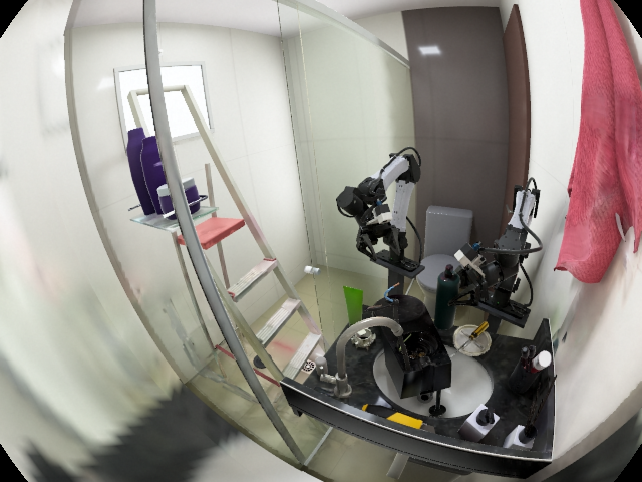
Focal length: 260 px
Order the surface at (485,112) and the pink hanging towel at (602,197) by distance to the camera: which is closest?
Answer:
the pink hanging towel at (602,197)
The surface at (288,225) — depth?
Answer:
2444 mm
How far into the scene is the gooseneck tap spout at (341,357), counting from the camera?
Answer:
496 mm
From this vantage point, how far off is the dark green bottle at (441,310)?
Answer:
589 mm
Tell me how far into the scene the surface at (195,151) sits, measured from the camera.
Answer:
1489 mm
